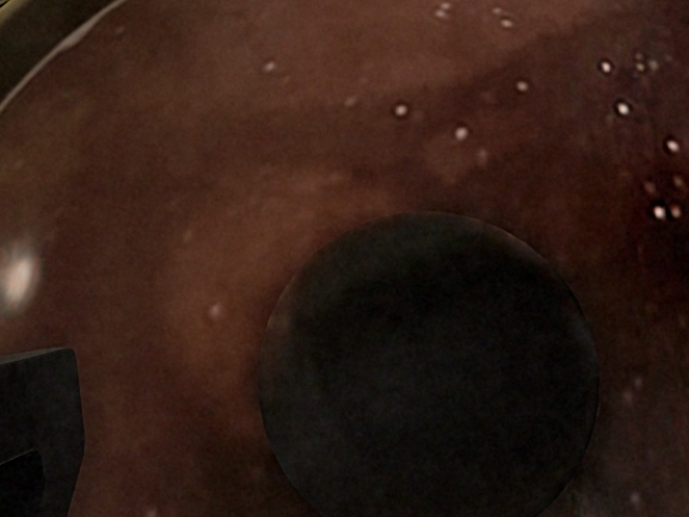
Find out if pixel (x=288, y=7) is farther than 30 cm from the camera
no
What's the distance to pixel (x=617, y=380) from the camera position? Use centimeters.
The depth is 16 cm.
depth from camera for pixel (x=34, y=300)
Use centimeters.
17 cm, roughly.
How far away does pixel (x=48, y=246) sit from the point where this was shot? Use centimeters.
The camera is 17 cm from pixel (x=48, y=246).
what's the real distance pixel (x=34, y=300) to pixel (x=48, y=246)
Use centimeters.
They're about 1 cm apart.
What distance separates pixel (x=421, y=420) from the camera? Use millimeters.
Its depth is about 126 mm.
